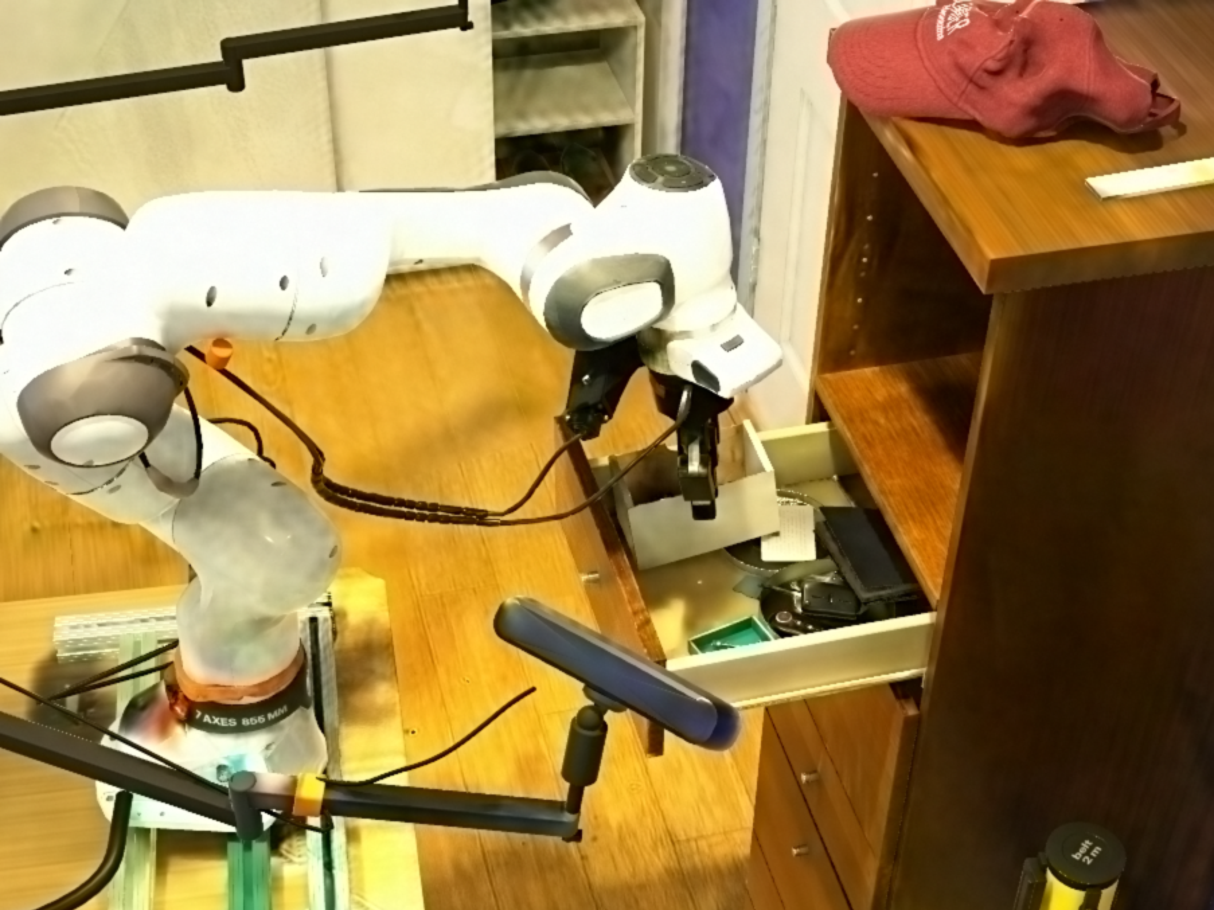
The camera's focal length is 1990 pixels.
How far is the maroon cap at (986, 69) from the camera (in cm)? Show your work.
Physical span ≈ 26.3 cm
Endpoints: (830, 69), (1149, 69)
Apparent span = 1149 − 830 = 319 px
Distance from the camera = focal length × physical span / apparent span = 1990 × 26.3 / 319 = 164.1 cm
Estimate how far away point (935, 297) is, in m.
1.976
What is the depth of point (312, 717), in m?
1.958
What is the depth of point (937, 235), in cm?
192.5
